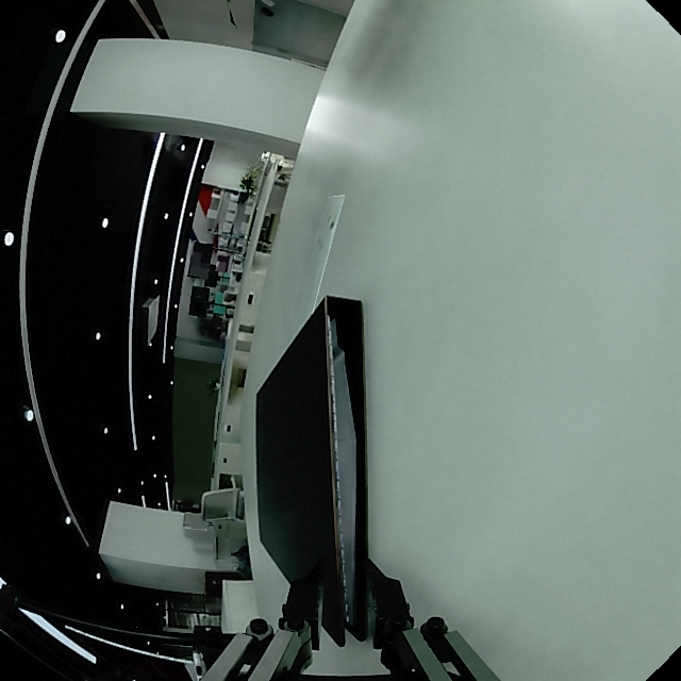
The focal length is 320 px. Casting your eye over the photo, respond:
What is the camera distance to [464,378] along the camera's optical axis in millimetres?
118

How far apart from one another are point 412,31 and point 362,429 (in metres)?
0.356

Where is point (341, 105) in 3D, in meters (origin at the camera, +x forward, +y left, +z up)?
(0.399, -0.001, 0.367)

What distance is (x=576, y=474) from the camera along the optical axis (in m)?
0.065

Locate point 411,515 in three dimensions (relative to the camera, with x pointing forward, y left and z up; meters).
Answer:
(0.131, -0.034, -0.083)

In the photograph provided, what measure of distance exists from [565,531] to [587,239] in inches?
3.39

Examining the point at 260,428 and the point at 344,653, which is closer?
the point at 344,653

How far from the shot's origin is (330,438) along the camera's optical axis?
0.570ft

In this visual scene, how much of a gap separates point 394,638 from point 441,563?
0.041 metres

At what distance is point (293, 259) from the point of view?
515 mm

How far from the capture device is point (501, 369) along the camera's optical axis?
101 mm

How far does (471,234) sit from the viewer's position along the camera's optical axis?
12.3cm

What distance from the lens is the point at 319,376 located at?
200mm

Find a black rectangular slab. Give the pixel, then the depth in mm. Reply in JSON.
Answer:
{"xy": [333, 498], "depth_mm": 161}

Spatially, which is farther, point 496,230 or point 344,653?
point 344,653

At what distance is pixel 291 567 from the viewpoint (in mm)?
234

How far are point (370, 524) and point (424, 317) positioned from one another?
0.122 metres

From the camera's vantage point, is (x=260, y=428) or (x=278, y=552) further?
(x=260, y=428)
